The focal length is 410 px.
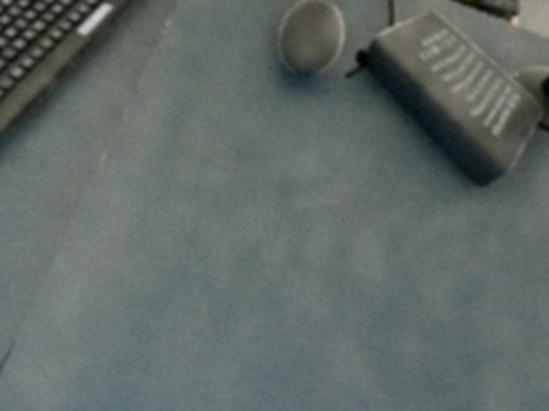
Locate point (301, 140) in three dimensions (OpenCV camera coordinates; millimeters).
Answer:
(17, -59, 420)

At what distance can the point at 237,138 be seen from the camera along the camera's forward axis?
399mm

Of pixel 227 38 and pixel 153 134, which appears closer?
pixel 153 134

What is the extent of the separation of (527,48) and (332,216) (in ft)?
1.16

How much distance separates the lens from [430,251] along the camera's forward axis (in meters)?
0.40

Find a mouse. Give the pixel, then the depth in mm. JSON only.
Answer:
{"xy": [307, 35], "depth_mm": 442}

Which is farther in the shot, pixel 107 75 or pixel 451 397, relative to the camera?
pixel 107 75

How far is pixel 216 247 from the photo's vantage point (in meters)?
0.34

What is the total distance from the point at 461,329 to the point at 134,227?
27.1 centimetres

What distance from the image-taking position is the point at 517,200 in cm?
45.8

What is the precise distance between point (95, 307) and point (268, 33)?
1.159ft

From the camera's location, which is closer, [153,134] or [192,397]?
[192,397]

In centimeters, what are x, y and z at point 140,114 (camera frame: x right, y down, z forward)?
(-13.0, -8.7, 38.0)

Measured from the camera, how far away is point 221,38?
1.516ft

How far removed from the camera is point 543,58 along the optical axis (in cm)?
58.6

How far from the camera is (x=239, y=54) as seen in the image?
45.7 centimetres

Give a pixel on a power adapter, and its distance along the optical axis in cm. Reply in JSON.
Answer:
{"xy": [486, 140], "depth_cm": 43.8}

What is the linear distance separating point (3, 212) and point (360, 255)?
34.7cm

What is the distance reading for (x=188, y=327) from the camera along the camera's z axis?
29.4cm
